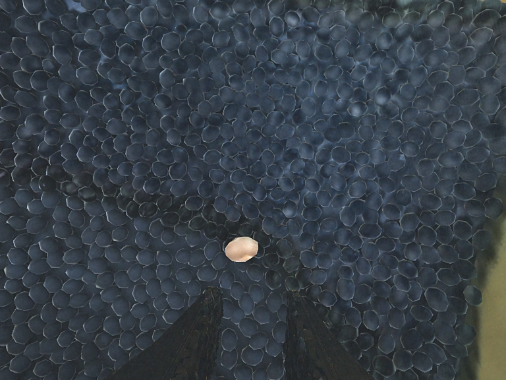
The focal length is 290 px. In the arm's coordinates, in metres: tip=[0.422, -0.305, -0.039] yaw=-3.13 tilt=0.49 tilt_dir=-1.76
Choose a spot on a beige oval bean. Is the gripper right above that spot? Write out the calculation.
Beige oval bean: pixel (241, 249)
Going straight down, the gripper lands at: (243, 273)
Gap right in the picture: about -0.003 m
Gap up in the picture: about 0.014 m
Picture right, in the arm's axes = (cos(yaw), sin(yaw)) = (cos(-3.13), sin(-3.13)) = (-1.000, -0.012)
Picture up, in the arm's axes = (-sin(yaw), cos(yaw)) = (0.012, -1.000)
Move = gap right * picture right + gap up * picture up = -0.003 * (-1.000, -0.012) + 0.014 * (0.012, -1.000) = (0.003, -0.014) m
Goal = tip + move = (0.422, -0.305) + (0.003, -0.014) = (0.425, -0.319) m
Distance to move = sqrt(0.003^2 + (-0.014)^2) = 0.014 m
Lined up (within 0.02 m)? 0.014 < 0.02, so yes
